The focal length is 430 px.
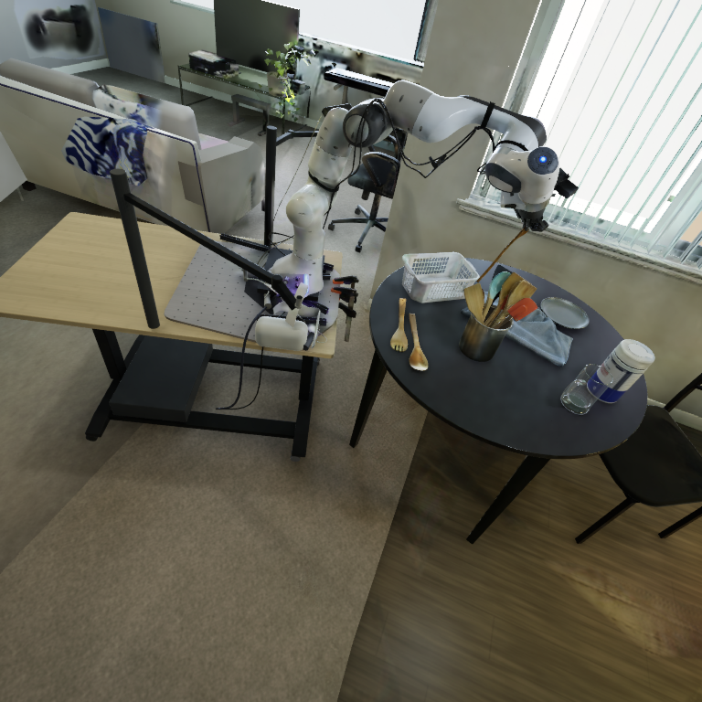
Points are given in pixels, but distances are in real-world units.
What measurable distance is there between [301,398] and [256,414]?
0.237 meters

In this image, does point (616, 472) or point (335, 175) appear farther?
point (616, 472)

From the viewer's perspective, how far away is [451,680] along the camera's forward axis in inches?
57.97

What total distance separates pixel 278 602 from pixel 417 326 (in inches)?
44.57

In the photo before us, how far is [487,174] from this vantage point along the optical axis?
1118 mm

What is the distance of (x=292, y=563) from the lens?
1.661 m

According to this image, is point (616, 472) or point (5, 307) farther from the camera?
point (616, 472)

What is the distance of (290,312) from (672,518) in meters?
2.089

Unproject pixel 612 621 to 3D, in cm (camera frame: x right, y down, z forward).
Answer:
(103.4, 106.6, 168.9)

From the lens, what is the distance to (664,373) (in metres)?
2.378

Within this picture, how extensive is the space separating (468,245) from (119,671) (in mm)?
2318

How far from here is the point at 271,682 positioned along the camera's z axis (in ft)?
4.578

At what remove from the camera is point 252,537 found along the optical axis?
67.15 inches

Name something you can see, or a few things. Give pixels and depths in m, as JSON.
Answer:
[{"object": "wooden spoon", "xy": [417, 355], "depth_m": 1.476}, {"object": "wooden spatula", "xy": [475, 303], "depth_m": 1.400}, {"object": "metal utensil holder", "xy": [480, 346], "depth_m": 1.467}, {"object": "white basket", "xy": [428, 290], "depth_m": 1.659}, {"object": "black chair", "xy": [663, 447], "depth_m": 1.798}]

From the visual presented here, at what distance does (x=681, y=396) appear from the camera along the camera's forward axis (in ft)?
6.220

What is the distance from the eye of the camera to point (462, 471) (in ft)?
6.798

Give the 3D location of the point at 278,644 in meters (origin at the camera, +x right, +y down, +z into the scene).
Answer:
(-0.250, 1.009, 1.470)

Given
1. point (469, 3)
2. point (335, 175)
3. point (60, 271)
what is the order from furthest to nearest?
point (469, 3) → point (60, 271) → point (335, 175)
